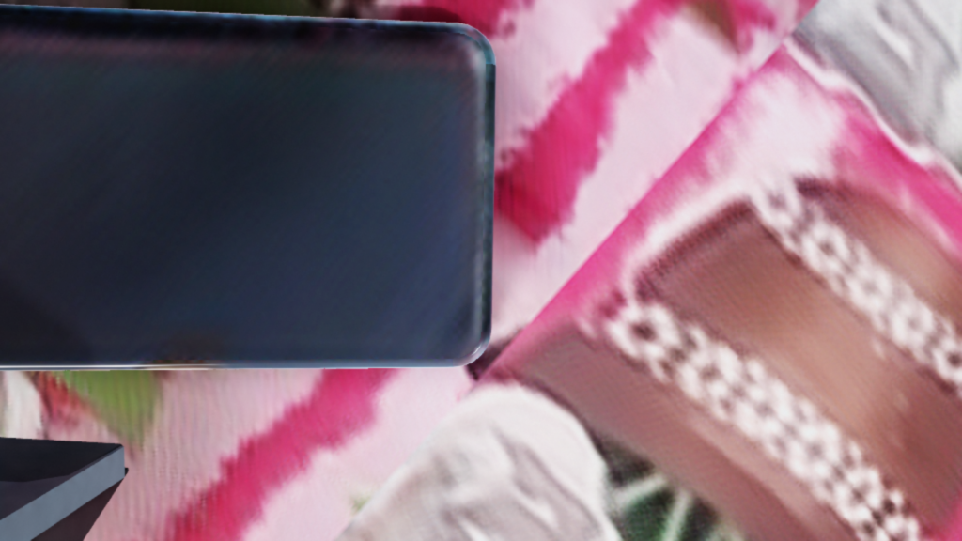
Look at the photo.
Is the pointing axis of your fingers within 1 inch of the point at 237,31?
No.

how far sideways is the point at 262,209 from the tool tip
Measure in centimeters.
Right by 3.0 centimeters.

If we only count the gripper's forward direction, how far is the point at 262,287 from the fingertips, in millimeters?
6 millimeters.

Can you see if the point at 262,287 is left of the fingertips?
No.

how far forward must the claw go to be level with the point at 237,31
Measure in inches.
0.2 inches.

